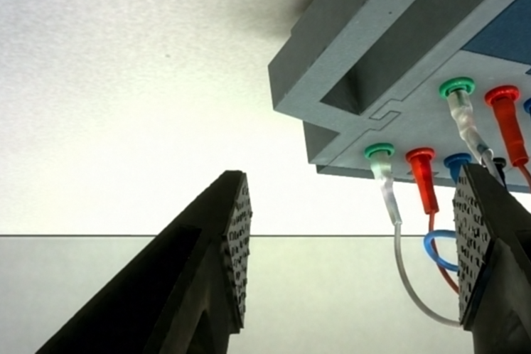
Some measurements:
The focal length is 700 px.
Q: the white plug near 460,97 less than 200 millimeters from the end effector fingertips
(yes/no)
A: yes
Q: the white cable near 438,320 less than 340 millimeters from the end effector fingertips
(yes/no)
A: yes
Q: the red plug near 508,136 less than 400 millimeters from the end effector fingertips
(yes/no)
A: yes
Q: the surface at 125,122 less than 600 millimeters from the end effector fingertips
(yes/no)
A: yes
